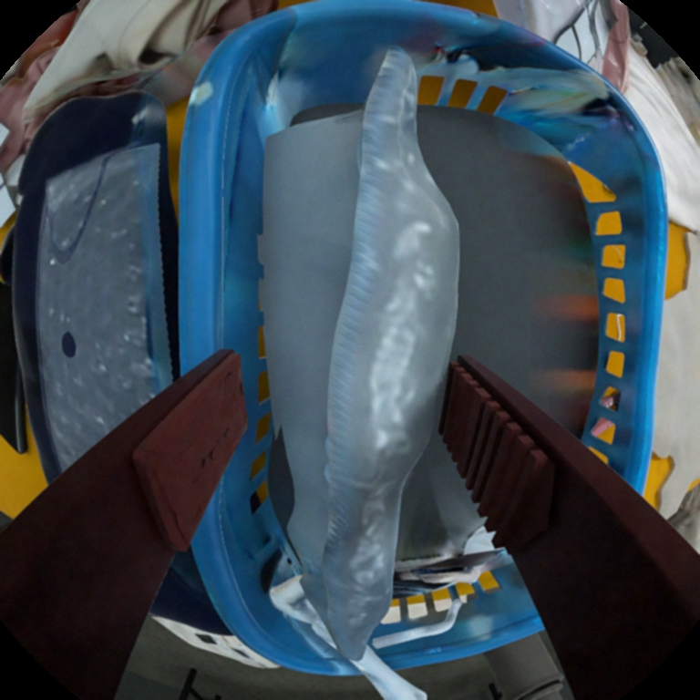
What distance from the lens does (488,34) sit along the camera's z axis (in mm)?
65

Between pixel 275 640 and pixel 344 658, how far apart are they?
0.035 m

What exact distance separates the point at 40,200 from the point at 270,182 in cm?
14.0

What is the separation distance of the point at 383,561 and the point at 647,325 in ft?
0.492

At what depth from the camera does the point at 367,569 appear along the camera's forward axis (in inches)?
2.56

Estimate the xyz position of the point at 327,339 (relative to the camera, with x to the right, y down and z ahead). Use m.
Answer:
(-0.007, -0.003, 0.100)

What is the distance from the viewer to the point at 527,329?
0.379 ft

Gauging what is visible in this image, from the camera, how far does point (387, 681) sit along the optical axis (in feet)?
0.246

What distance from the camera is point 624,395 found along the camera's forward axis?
0.356 ft

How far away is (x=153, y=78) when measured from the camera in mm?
123

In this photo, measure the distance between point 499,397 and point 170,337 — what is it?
144mm

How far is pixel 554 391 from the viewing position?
0.120 m

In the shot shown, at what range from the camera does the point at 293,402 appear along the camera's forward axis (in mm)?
112

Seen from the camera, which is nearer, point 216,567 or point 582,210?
point 216,567

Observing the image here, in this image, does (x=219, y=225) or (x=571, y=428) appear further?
(x=571, y=428)

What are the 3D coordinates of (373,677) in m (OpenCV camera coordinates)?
(0.010, 0.142, 0.077)

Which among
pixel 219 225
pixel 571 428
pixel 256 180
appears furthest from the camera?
pixel 571 428
